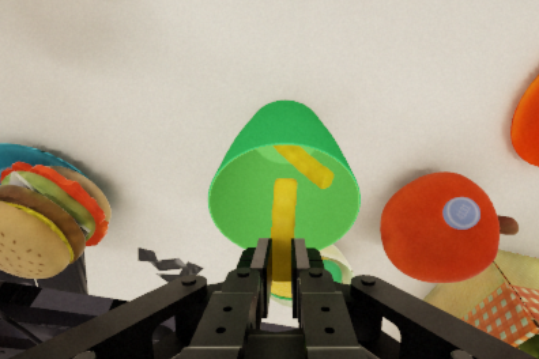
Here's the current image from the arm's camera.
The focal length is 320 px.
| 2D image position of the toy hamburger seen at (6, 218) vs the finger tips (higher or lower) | higher |
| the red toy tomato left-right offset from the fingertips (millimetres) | 99 right |
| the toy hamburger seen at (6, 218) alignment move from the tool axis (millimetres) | 165 left / 11 up |
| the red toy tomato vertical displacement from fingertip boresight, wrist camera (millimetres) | 11 up |
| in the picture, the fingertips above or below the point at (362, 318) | above |
